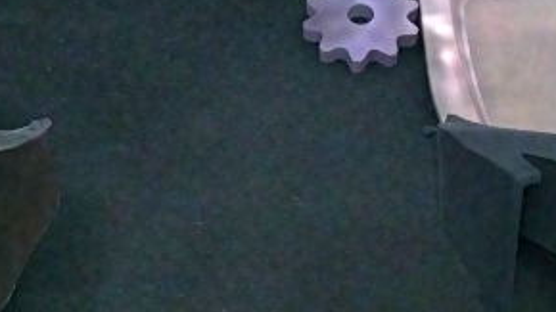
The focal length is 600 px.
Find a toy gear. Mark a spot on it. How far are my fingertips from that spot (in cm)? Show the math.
Where the fingertips would meet: at (239, 146), depth ≈ 9.6 cm
Toy gear: at (344, 43), depth ≈ 27.3 cm
Ahead = object depth - fingertip depth = 27.3 - 9.6 = 17.7 cm
Right of the fingertips ≈ 4.4 cm
Down from the fingertips ≈ -2.8 cm
Straight-line distance = √(ahead² + right² + down²) = √(17.7² + 4.4² + (-2.8)²) = 18.5 cm
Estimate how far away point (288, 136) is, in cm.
25.9
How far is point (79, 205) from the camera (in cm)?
25.1
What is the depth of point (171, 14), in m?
0.306
